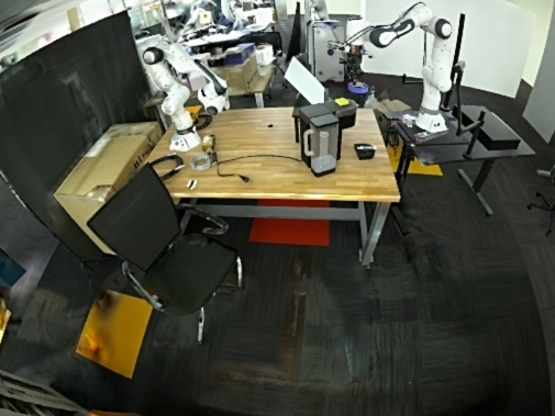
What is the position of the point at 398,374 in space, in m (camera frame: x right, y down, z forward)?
(0.724, 1.000, 1.223)

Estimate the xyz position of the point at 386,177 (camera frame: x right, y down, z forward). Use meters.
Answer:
(0.566, -0.160, 1.272)

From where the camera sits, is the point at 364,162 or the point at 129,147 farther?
the point at 129,147

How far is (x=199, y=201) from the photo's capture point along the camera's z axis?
2.332 meters

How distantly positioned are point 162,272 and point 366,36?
1.597m

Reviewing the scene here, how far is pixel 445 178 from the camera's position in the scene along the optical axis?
223.5 centimetres

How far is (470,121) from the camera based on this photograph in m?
1.431

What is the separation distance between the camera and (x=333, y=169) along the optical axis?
1306 millimetres

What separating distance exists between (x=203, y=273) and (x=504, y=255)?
2332 mm

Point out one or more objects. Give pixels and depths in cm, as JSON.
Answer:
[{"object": "white board", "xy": [313, 97], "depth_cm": 135.9}, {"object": "black coiled cable", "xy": [164, 158], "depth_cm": 156.1}, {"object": "chair", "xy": [197, 257], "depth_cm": 137.3}, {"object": "water tank lid", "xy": [329, 122], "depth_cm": 109.3}]

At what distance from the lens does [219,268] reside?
131.9cm

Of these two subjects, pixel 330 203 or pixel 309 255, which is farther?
pixel 330 203

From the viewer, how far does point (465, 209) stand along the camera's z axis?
1.961 meters

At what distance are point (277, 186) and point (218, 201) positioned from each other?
1.142m

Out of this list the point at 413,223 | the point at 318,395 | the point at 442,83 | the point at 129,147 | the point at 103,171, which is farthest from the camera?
the point at 413,223

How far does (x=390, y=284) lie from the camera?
1627 mm

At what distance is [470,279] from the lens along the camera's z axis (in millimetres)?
1535

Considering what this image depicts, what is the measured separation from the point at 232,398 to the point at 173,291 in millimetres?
745
